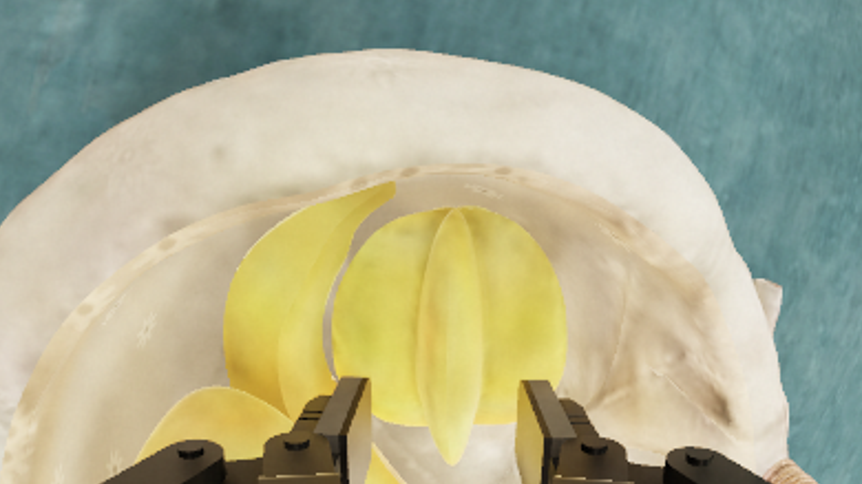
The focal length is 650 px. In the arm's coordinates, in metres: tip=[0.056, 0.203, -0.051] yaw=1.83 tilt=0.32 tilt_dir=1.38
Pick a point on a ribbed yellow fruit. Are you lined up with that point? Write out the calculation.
Ribbed yellow fruit: pixel (465, 281)
Where the gripper would land: (432, 404)
Offset right in the picture ≈ 0.008 m
Offset up in the picture ≈ 0.032 m
Picture right, in the arm's axes = (cos(yaw), sin(yaw)) = (cos(1.83), sin(1.83)) = (-0.256, 0.967)
Picture up, in the arm's axes = (-sin(yaw), cos(yaw)) = (-0.967, -0.256)
Move = offset right × picture right + offset up × picture up = 0.008 × (-0.256, 0.967) + 0.032 × (-0.967, -0.256) = (-0.033, 0.000) m
Target = tip + move = (0.056, 0.203) + (-0.033, 0.000) = (0.023, 0.203) m
Length of the move = √((-0.033)² + 0.000²) = 0.033 m
Lined up (within 0.02 m)? 0.033 ≥ 0.02, so no
